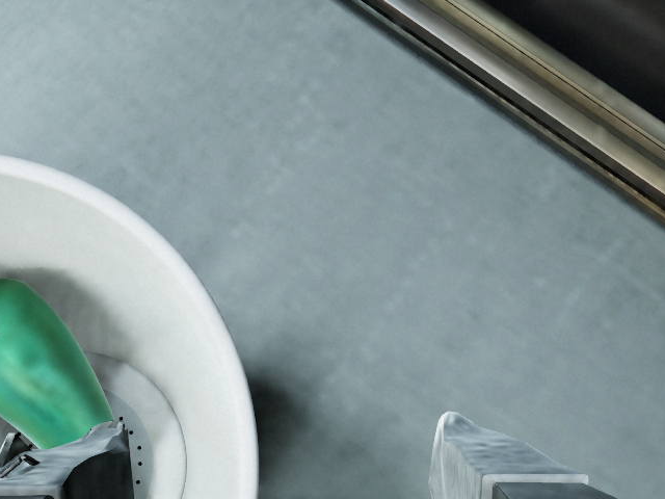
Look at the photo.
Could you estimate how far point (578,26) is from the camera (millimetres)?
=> 300
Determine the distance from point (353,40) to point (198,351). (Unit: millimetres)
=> 125
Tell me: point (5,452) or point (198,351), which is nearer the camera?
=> point (5,452)
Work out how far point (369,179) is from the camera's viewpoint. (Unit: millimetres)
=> 295
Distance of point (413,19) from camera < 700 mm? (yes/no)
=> yes
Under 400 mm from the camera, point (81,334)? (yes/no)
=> yes
